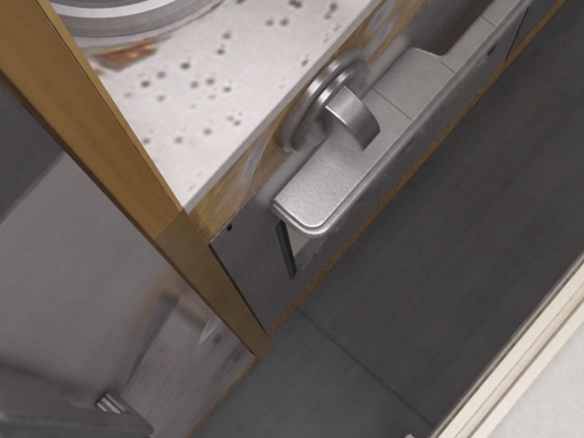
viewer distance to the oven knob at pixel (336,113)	44.4 centimeters
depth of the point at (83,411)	39.6 centimeters
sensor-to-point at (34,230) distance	29.3 centimeters
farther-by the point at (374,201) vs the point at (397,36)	34.2 centimeters
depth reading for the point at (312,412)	93.1 centimeters
